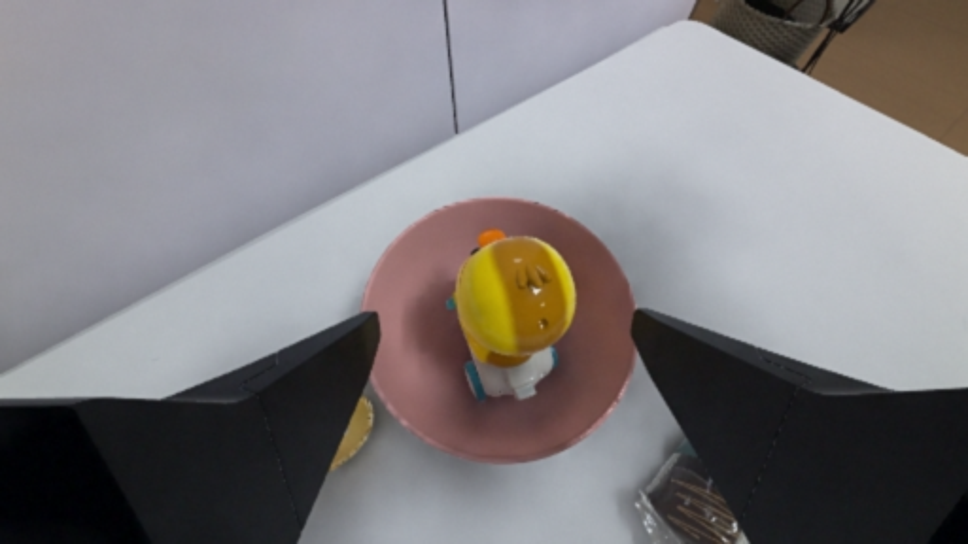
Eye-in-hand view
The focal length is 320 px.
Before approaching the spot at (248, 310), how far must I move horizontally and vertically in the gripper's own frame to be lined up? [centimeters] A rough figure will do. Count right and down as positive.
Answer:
-19, +6
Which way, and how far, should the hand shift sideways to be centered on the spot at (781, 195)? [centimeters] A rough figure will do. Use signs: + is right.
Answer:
+28
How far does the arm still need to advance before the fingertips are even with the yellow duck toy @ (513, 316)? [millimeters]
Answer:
7
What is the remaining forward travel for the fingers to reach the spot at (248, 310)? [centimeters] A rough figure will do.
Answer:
13
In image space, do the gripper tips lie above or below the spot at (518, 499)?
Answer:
above
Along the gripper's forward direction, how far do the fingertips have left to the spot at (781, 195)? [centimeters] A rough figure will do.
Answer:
21
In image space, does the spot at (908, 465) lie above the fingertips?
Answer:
no
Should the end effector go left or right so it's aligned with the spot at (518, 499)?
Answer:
right
